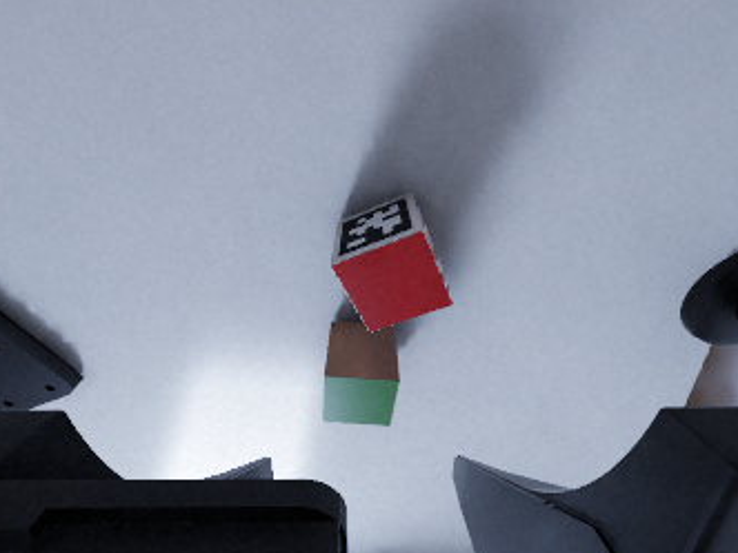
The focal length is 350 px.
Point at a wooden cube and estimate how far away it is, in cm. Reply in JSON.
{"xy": [352, 398], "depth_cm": 18.5}
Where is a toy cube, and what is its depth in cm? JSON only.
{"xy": [403, 289], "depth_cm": 14.8}
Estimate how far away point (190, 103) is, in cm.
14.8
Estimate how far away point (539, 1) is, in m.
0.129
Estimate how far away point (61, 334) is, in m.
0.220
